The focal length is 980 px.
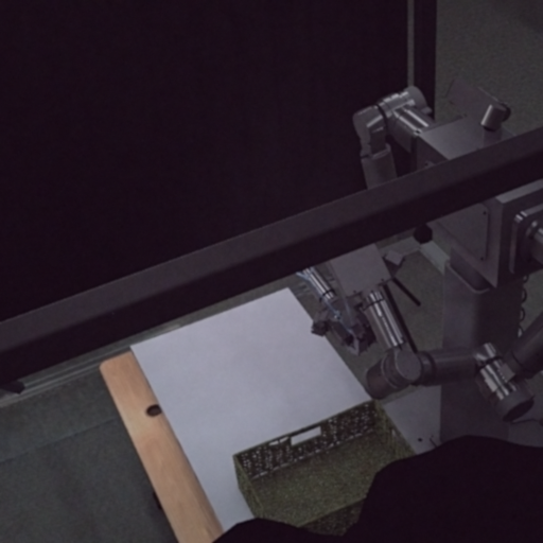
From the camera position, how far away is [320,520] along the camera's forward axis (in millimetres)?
2151

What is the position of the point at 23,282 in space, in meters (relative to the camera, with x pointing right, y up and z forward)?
(-0.913, -0.041, 3.623)

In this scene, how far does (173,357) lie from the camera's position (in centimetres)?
274.5

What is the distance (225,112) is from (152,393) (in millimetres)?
1424

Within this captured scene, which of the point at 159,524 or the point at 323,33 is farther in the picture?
the point at 323,33

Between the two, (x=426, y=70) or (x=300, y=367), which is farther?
(x=426, y=70)

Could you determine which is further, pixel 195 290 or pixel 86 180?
pixel 86 180

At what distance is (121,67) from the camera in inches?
132.42

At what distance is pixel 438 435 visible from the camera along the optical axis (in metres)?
2.716

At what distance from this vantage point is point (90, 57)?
3.315 meters

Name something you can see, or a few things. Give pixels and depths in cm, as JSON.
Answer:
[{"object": "green woven basket", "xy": [345, 518], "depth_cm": 218.0}]

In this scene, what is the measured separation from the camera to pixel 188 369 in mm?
2704

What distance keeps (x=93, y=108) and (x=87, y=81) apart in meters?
0.107

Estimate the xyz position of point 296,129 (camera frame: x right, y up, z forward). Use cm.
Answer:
(10.1, 57.4, 398.3)

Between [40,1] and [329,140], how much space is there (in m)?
1.398

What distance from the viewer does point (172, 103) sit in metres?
3.587

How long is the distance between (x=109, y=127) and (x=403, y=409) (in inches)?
58.43

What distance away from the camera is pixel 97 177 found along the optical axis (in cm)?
355.6
